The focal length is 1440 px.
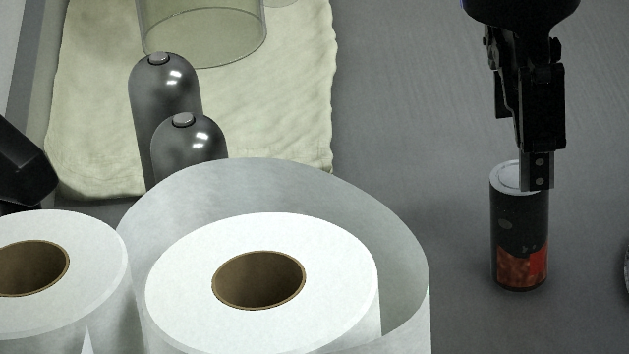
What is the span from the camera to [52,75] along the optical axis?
1.227 meters

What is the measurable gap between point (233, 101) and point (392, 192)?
0.645ft

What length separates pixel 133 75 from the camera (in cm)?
90.8

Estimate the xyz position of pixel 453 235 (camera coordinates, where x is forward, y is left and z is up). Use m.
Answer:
(1.083, -0.105, -0.044)

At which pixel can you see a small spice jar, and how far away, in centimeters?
[508, 256], 100.3 centimeters

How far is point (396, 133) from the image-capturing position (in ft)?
3.956

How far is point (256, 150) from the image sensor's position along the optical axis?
118.9 centimetres

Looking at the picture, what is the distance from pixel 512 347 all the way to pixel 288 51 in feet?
1.455

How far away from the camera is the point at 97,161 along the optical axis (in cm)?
119.4

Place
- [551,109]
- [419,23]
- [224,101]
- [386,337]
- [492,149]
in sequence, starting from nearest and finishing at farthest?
[386,337] → [551,109] → [492,149] → [224,101] → [419,23]

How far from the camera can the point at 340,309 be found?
596 mm

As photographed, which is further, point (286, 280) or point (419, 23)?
point (419, 23)

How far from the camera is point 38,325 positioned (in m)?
0.603

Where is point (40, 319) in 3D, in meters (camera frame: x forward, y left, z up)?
(0.607, 0.116, -0.060)

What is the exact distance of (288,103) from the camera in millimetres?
1244

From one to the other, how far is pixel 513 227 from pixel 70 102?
0.444 meters

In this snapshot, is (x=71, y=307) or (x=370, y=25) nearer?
(x=71, y=307)

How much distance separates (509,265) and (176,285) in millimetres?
437
